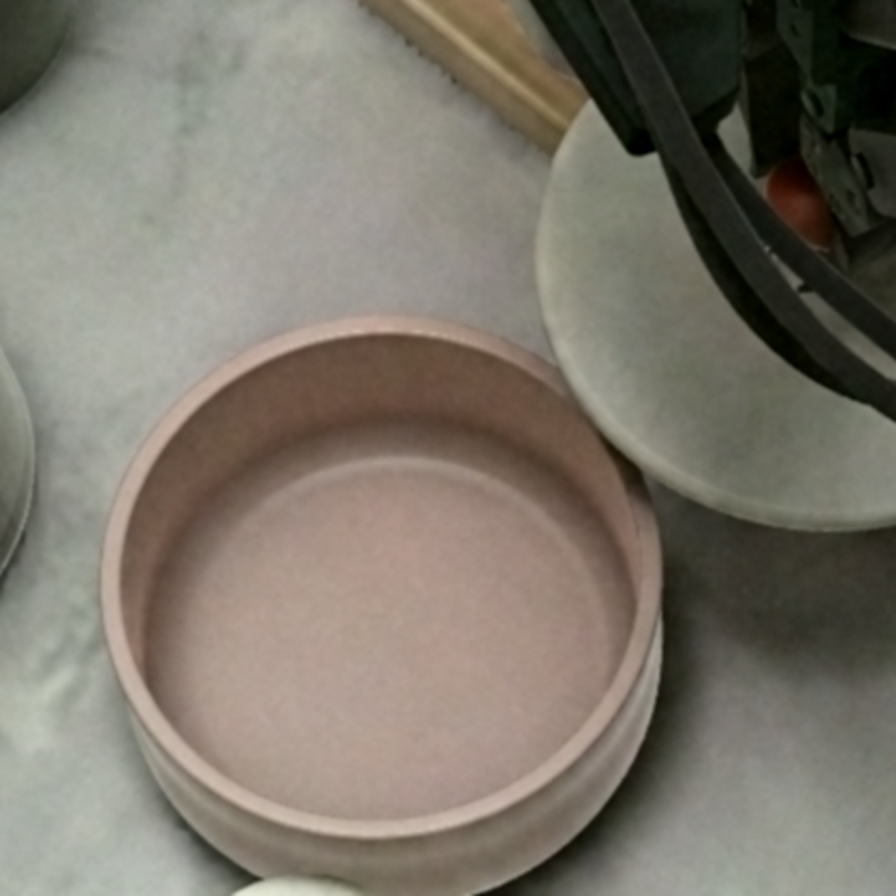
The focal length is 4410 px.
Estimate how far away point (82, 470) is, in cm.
92.3
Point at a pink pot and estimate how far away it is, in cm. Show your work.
Location: (359, 487)
Edge pixels: (100, 605), (661, 605)
Size in pixels = 661 - 100 = 561 px
True size ≈ 10.8 cm
Distance from the camera = focal length * true size / size in pixels = 4410 * 10.8 / 561 = 84.9 cm
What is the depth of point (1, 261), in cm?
94.3
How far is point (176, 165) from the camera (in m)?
0.953
